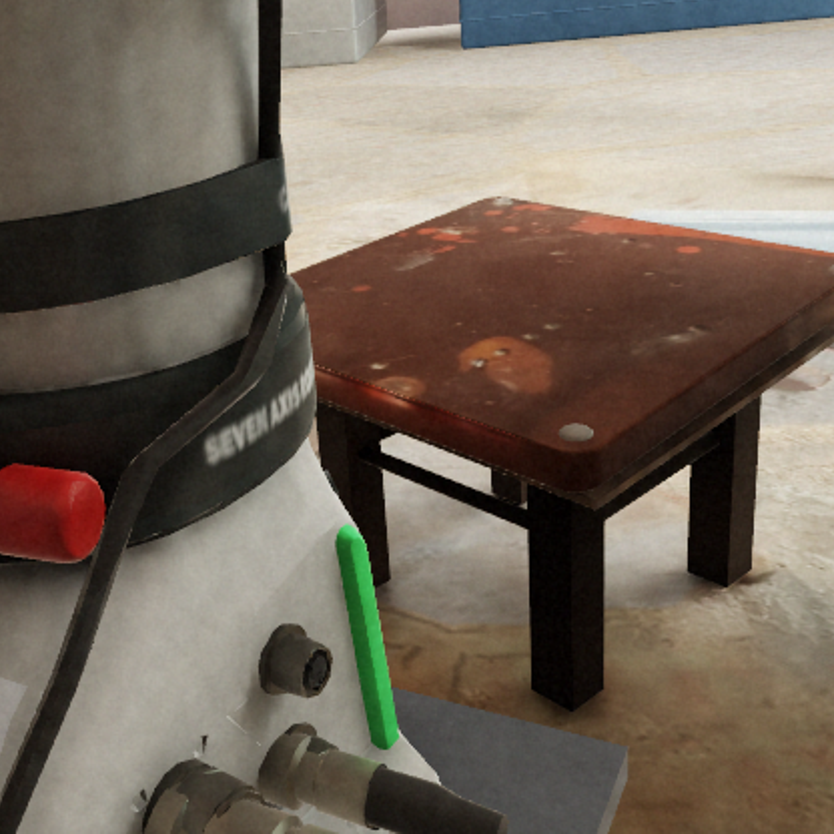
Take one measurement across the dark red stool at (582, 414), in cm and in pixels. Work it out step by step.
True size ~ 31.4 cm
Opposite edges: (303, 268), (755, 505)
Size in the image = sqrt((755 - 303)**2 + (505 - 268)**2) = 510 px
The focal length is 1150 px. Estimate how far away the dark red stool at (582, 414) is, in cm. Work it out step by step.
Distance from the camera = focal length * true size / size in the image = 1150 * 31.4 / 510 = 70.8 cm
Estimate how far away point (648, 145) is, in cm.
185.1
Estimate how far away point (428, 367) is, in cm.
59.5
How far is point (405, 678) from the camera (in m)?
0.665
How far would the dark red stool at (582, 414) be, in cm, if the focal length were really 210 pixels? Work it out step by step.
Distance from the camera = focal length * true size / size in the image = 210 * 31.4 / 510 = 12.9 cm
